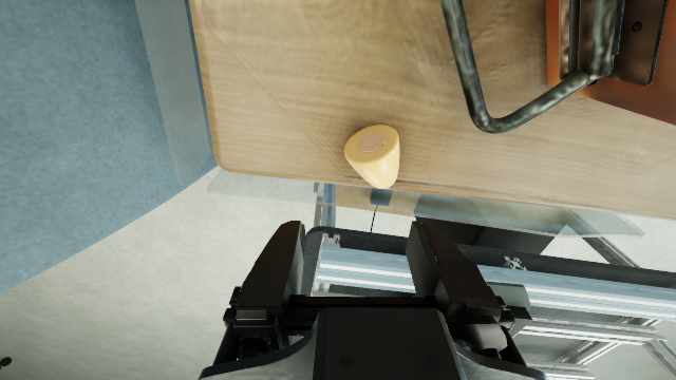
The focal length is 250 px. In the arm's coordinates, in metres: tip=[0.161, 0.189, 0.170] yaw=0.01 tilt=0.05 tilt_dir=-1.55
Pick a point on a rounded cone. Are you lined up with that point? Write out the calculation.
Rounded cone: at (376, 148)
Where the gripper would land: (350, 160)
Gap right in the image ≈ 0.015 m
Gap up in the image ≈ 0.024 m
Image right, in the arm's axes = (cos(yaw), sin(yaw)) = (cos(0.01), sin(0.01)) = (1.000, 0.010)
Image up, in the arm's axes = (-sin(yaw), cos(yaw)) = (-0.010, 1.000)
Move = gap right × image right + gap up × image up = 0.015 × (1.000, 0.010) + 0.024 × (-0.010, 1.000) = (0.015, 0.024) m
New position = tip + move = (0.161, 0.189) + (0.015, 0.024) = (0.176, 0.213) m
Distance to move = √(0.015² + 0.024²) = 0.028 m
Lined up (within 0.02 m)? 0.028 ≥ 0.02, so no
